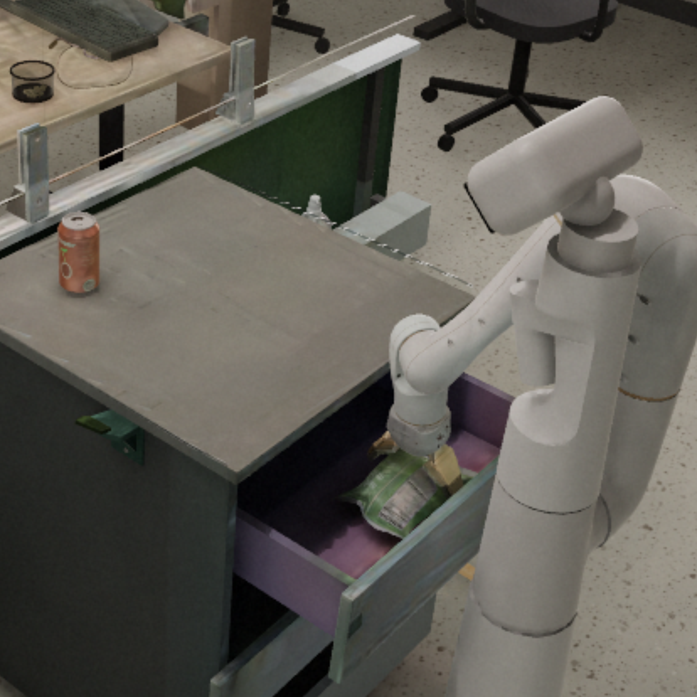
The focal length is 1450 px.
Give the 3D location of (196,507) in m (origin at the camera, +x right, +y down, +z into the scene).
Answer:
(-0.221, 0.228, 2.111)

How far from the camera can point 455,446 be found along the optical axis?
2460 mm

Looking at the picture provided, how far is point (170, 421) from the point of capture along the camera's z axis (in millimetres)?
2085

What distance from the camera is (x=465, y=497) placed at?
218.0 cm

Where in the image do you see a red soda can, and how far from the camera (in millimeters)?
(81, 275), 2301 millimeters

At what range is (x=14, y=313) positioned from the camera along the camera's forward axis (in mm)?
2266

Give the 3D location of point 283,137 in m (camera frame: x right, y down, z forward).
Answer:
(-0.144, -0.468, 3.196)

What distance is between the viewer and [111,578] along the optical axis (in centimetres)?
233.5

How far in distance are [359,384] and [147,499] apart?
360 mm

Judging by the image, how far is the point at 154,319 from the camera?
2.290 metres

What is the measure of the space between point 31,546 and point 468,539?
744 millimetres

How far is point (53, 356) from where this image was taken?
7.171 feet

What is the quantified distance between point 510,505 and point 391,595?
22.2 centimetres

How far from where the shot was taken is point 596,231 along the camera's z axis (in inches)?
70.59

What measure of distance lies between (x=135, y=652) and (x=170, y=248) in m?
0.667
